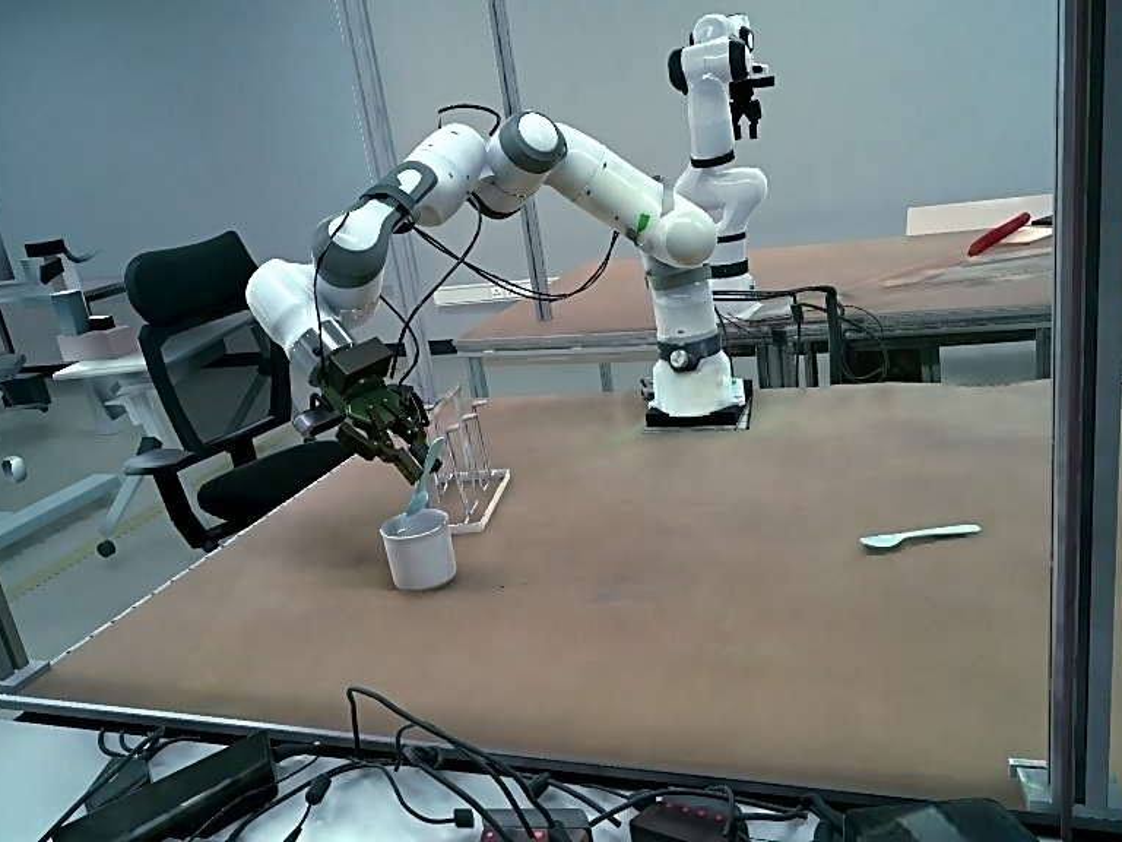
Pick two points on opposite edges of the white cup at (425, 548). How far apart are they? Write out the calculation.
Real span ~ 8.8 cm
Edge pixels: (388, 557), (452, 543)
Span in pixels = sqrt((452 - 388)**2 + (557 - 543)**2) = 66 px
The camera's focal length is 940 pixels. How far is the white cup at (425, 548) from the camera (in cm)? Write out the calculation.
Depth = focal length * real span / span in pixels = 940 * 8.8 / 66 = 125.3 cm
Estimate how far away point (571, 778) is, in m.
0.905
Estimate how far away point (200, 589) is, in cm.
139.2
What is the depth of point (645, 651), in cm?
106.5
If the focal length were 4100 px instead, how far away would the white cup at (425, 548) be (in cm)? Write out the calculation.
Depth = focal length * real span / span in pixels = 4100 * 8.8 / 66 = 546.7 cm
